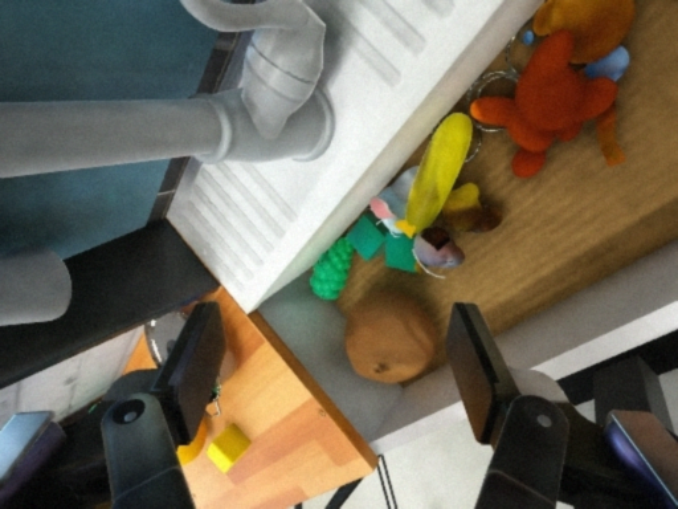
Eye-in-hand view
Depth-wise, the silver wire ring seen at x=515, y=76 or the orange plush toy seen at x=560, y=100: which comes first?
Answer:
The orange plush toy.
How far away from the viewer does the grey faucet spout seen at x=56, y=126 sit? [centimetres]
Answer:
11.2 centimetres.
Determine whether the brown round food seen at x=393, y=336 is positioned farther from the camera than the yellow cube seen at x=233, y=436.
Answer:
No.
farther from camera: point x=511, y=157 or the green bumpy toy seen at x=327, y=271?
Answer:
The green bumpy toy seen at x=327, y=271.
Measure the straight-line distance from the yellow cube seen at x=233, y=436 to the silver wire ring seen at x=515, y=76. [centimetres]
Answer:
39.6 centimetres.
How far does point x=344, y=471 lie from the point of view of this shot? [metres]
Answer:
0.318 metres.
